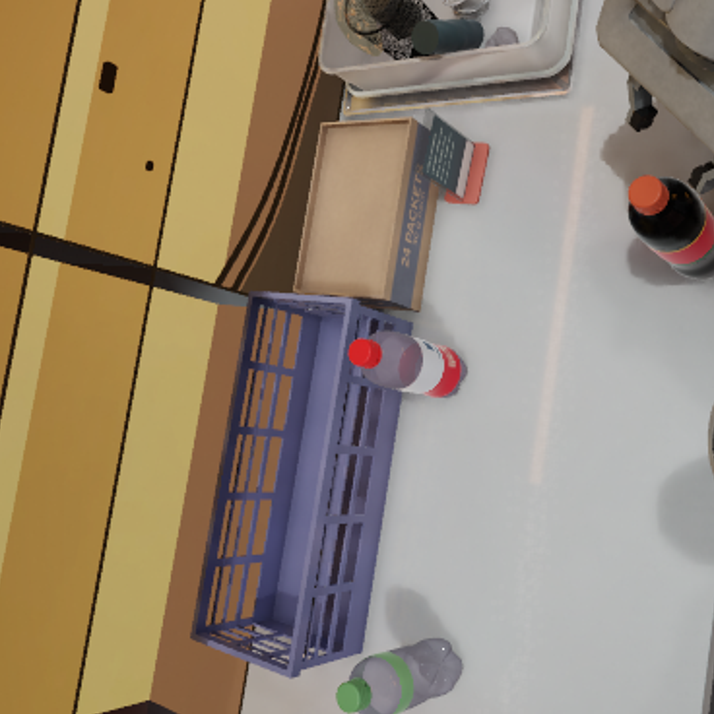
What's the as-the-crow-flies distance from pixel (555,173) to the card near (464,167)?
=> 0.116 metres.
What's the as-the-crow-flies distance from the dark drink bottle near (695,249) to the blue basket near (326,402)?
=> 0.536 metres.
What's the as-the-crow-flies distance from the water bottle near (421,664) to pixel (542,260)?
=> 0.478 metres.
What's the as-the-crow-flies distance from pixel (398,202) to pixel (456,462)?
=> 0.324 metres.
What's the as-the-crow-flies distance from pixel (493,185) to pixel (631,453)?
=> 0.371 metres.
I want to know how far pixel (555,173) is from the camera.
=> 1.003 metres.
